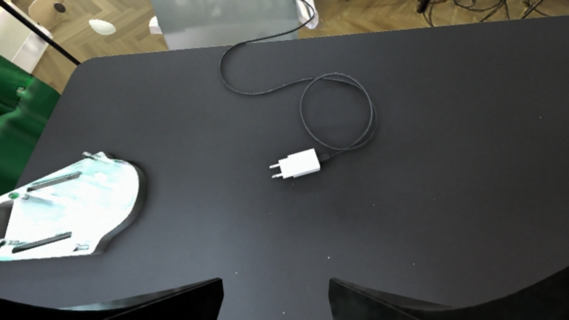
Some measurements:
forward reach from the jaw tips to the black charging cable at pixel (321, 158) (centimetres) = 27.2
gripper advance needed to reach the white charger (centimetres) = 25.2
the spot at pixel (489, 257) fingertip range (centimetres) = 36.6
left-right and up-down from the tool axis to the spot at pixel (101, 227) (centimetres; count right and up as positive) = (-30.1, -12.3)
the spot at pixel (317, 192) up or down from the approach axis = down
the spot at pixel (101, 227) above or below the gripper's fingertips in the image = above
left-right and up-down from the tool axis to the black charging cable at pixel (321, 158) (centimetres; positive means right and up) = (6.9, -2.0)
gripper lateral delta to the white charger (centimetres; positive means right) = 2.6
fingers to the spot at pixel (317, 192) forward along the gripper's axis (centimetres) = 24.3
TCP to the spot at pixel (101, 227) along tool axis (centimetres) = 21.6
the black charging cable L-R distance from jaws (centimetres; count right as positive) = 6.9
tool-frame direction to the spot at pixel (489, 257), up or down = down
